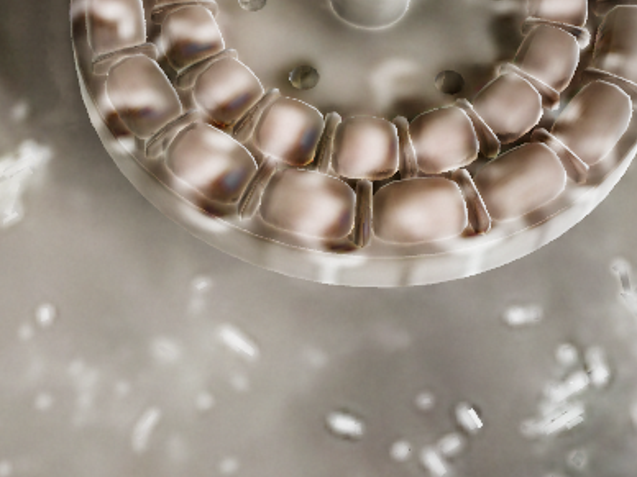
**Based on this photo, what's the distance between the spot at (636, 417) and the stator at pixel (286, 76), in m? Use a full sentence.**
distance from the spot at (636, 417) to the stator at pixel (286, 76) is roughly 0.118 metres

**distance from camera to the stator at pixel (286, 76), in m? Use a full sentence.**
The distance from the camera to the stator at pixel (286, 76) is 0.319 metres.

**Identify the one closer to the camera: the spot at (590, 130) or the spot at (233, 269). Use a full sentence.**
The spot at (590, 130) and the spot at (233, 269) differ in depth, and the closer of them is the spot at (590, 130).

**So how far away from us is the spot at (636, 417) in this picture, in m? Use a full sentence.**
The depth of the spot at (636, 417) is 0.345 metres.

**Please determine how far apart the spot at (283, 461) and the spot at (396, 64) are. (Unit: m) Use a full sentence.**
The spot at (283, 461) and the spot at (396, 64) are 0.099 metres apart.

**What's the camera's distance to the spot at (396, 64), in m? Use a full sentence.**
The z-distance from the camera to the spot at (396, 64) is 0.322 metres.

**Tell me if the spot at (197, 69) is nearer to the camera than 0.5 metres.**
Yep.

